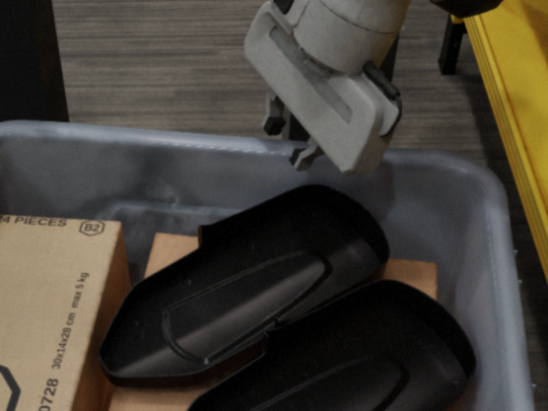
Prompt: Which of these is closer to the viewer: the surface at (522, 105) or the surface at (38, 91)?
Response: The surface at (38, 91).

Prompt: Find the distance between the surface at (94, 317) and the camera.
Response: Approx. 864 mm.

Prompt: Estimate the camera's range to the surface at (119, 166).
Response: Approx. 1011 mm.

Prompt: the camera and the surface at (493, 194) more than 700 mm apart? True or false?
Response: True.

